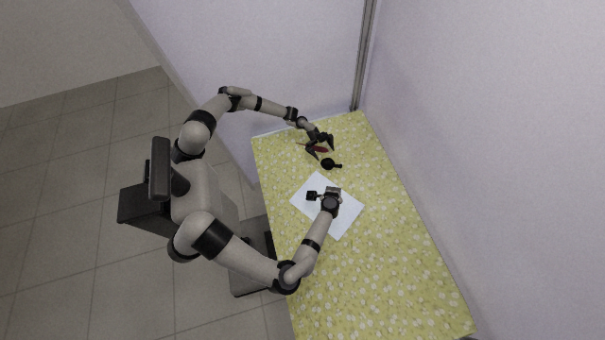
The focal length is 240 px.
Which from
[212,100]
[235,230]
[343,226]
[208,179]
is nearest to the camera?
[208,179]

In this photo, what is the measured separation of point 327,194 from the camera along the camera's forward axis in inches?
35.02

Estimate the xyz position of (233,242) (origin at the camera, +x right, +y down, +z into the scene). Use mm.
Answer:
(-172, 180, 601)

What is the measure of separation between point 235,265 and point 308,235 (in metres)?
0.245

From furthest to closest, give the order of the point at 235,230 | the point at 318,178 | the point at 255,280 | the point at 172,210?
the point at 318,178, the point at 235,230, the point at 172,210, the point at 255,280

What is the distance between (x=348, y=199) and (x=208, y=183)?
655 millimetres

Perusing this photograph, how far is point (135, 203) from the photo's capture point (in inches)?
27.52

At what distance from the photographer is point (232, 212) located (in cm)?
98.3

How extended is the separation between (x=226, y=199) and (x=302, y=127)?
1.488 ft

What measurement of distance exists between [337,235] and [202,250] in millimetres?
641

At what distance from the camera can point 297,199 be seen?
116.6 centimetres

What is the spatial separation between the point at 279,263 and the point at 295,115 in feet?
2.159

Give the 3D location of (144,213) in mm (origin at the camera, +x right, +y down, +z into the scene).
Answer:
(-446, 124, 682)

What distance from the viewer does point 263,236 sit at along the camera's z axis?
1.655 metres

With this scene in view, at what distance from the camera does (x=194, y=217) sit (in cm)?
57.8

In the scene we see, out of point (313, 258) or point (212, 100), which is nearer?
point (313, 258)

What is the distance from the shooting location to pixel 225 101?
0.884 meters

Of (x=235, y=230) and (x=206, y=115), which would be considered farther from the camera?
(x=235, y=230)

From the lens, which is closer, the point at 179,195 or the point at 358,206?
the point at 179,195

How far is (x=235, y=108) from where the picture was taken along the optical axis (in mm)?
951

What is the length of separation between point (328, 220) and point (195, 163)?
1.499ft

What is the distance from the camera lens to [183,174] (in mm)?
729

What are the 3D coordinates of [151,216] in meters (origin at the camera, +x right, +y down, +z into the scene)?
(-0.441, 0.137, 0.709)
